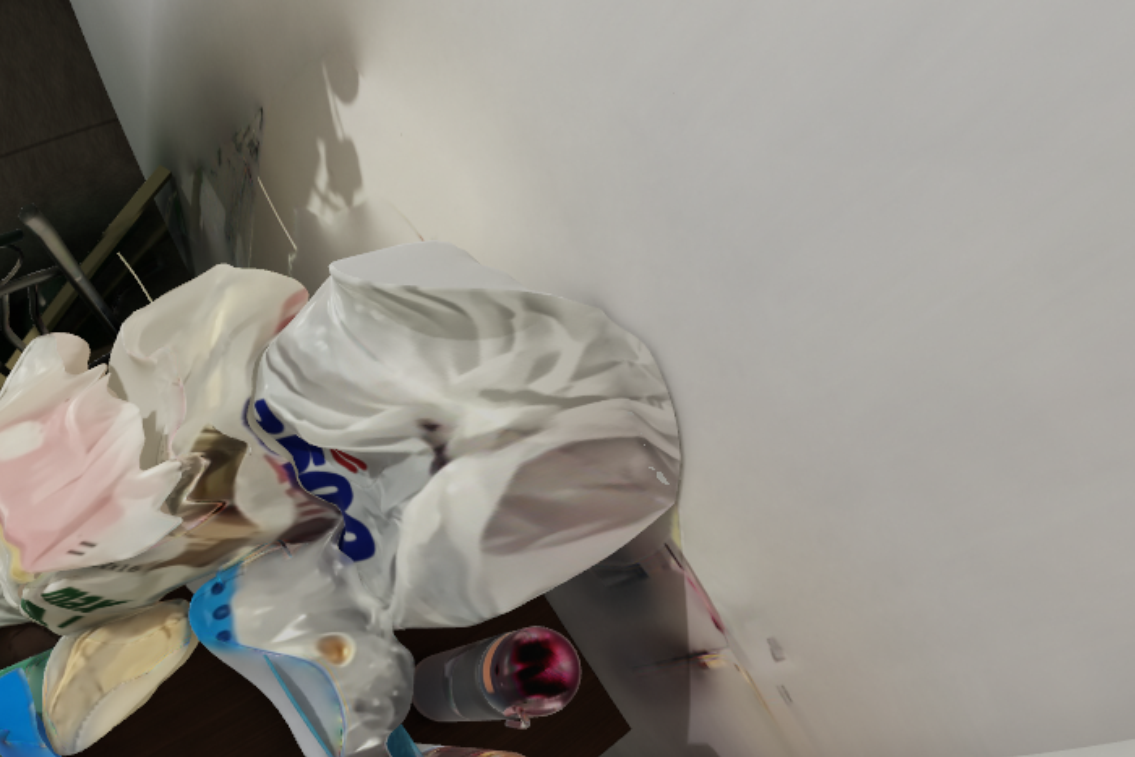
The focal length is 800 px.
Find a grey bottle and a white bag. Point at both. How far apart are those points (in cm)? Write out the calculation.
Grey bottle: at (454, 691), depth ~ 65.3 cm
White bag: at (425, 350), depth ~ 62.0 cm
Offset in the image plane ~ 29.7 cm
Depth offset = 65.3 - 62.0 = 3.3 cm
Straight-line distance = sqrt(offset in the image plane**2 + depth offset**2) = sqrt(29.7**2 + 3.3**2) = 29.9 cm
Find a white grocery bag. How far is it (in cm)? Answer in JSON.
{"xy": [62, 454], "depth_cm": 62.5}
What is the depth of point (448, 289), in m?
0.597
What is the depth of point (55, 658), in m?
0.610
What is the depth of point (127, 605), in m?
0.625
